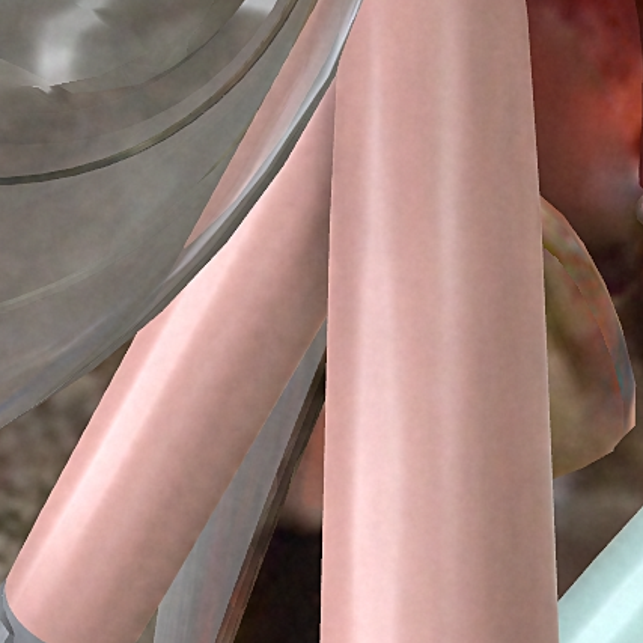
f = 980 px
| camera depth of the spot at pixel (291, 438) | 8.1 in |
| the pink handled brush at (416, 598) / the spot at pixel (79, 551) distance | 3.3 in |
| real distance the spot at pixel (300, 295) to the spot at pixel (191, 633) | 6.0 in |
| range to the pink handled brush at (416, 598) | 3.8 in |
